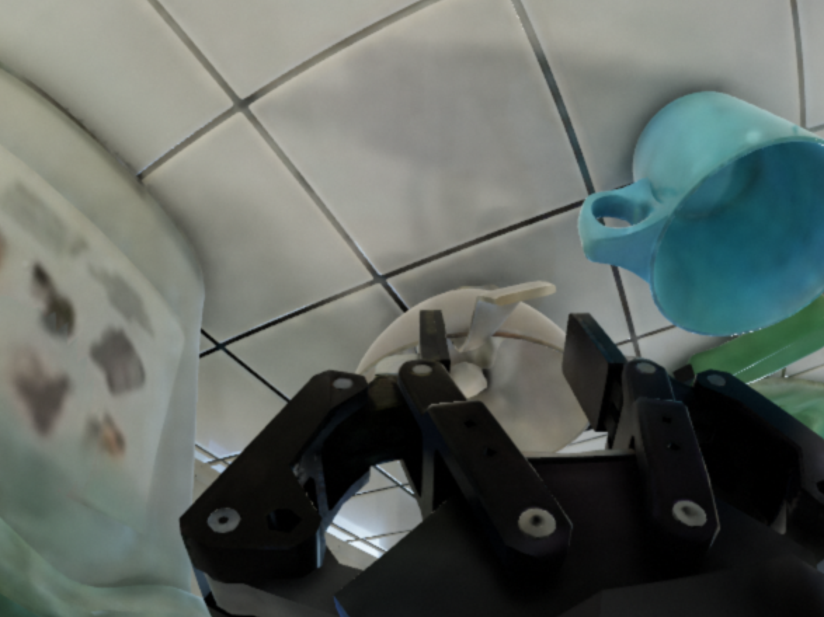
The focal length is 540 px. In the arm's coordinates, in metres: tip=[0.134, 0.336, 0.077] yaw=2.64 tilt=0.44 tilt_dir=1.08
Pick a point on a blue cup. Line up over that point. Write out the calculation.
Blue cup: at (712, 206)
Going straight down, the gripper lands at: (477, 189)
Gap right in the image ≈ 0.115 m
Gap up in the image ≈ 0.003 m
Image right, in the arm's axes = (cos(yaw), sin(yaw)) = (cos(2.64), sin(2.64)) = (-0.877, 0.481)
Image up, in the arm's axes = (-sin(yaw), cos(yaw)) = (-0.481, -0.877)
Move = gap right * image right + gap up * image up = 0.115 * (-0.877, 0.481) + 0.003 * (-0.481, -0.877) = (-0.102, 0.053) m
New position = tip + move = (0.134, 0.336) + (-0.102, 0.053) = (0.032, 0.389) m
Distance to move = sqrt((-0.102)^2 + 0.053^2) = 0.115 m
Lined up before the move (within 0.02 m)? 0.115 >= 0.02, so no
